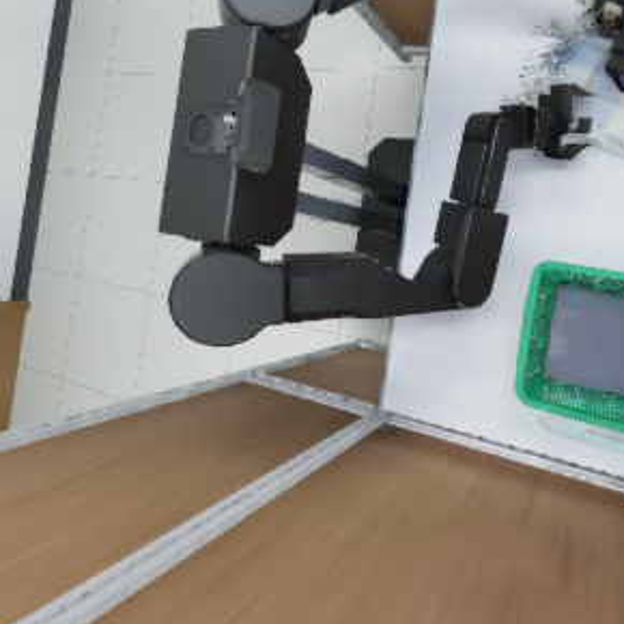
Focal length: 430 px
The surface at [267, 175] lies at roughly 57 cm from the camera.
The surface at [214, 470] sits 87 cm from the camera.
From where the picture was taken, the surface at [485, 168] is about 61 cm away.
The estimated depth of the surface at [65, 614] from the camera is 57 cm.
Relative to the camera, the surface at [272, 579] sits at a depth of 62 cm.
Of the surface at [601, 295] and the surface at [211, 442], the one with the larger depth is the surface at [211, 442].
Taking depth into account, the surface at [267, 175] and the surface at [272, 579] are 50 cm apart.
